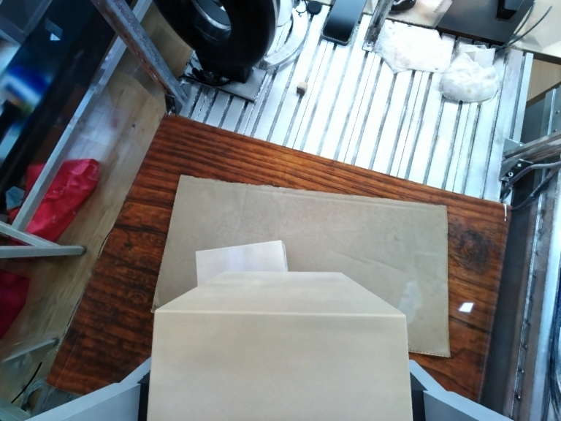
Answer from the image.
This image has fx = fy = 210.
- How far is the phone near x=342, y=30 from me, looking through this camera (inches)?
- Around 20.2 in.
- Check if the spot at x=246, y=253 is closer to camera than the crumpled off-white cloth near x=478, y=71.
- Yes.
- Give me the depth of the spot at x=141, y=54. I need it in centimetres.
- Around 36.8 cm.
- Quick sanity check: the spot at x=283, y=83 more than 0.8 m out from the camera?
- No.
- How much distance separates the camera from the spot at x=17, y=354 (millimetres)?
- Around 961 mm.
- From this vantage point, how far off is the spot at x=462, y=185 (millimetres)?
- Around 463 mm.
